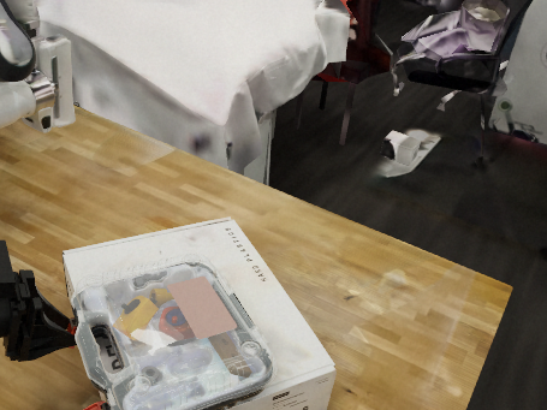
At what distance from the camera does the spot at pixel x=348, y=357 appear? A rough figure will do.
44in or so.

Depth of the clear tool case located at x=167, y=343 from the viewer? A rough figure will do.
Approximately 33in.

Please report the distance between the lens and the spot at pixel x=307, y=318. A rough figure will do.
Close to 46in.

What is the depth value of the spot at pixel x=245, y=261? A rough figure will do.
Somewhere near 45in.

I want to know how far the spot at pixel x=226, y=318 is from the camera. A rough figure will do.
35in, roughly.

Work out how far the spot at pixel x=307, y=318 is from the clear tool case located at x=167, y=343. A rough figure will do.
Approximately 15in.

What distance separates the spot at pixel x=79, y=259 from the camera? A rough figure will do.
Its depth is about 43in.

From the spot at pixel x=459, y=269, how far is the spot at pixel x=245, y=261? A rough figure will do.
20in

